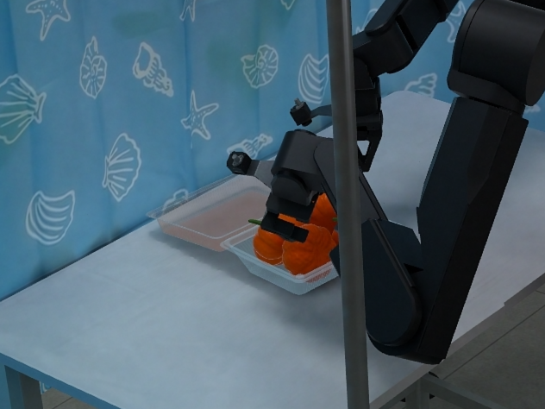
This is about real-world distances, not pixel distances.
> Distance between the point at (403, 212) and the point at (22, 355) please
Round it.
0.7 m
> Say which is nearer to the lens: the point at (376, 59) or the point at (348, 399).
the point at (348, 399)
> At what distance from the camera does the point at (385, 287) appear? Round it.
2.2 m
